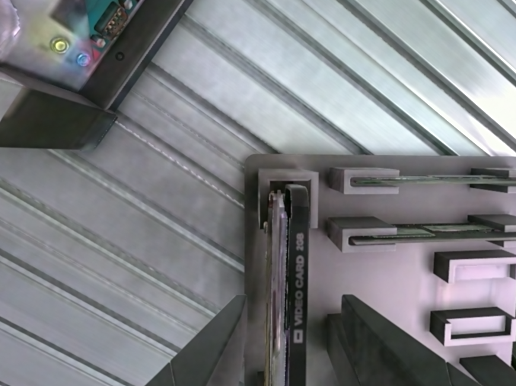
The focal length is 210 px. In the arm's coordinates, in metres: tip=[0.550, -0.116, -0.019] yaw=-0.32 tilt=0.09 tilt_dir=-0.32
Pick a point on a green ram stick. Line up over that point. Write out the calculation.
Green ram stick: at (421, 230)
Spot straight below the gripper: (292, 300)
Error right in the picture ≈ 0.096 m
Error up in the picture ≈ 0.009 m
Picture right, in the arm's axes = (cos(yaw), sin(yaw)) = (cos(-0.32), sin(-0.32)) = (0.949, -0.315)
Picture up, in the arm's axes = (-sin(yaw), cos(yaw)) = (0.315, 0.949)
Move = error right × picture right + error up × picture up = 0.096 × (0.949, -0.315) + 0.009 × (0.315, 0.949) = (0.094, -0.022) m
Goal = tip + move = (0.550, -0.116) + (0.094, -0.022) = (0.644, -0.138) m
Length of the move = √(0.094² + (-0.022)²) = 0.097 m
Already lined up (within 0.02 m)? 0.097 ≥ 0.02, so no
